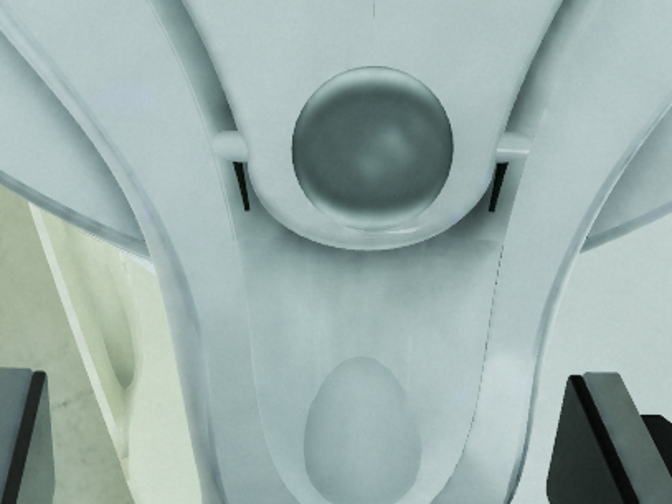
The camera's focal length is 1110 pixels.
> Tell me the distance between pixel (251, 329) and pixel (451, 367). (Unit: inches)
About 0.8 inches.
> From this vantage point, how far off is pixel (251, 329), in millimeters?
Estimated at 108 millimeters.
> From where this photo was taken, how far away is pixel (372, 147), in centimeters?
Approximately 10.6 centimeters.
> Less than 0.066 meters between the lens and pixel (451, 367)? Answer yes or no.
no
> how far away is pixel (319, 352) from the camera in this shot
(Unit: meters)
0.117 meters, roughly.
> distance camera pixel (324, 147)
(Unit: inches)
About 4.2 inches from the camera.
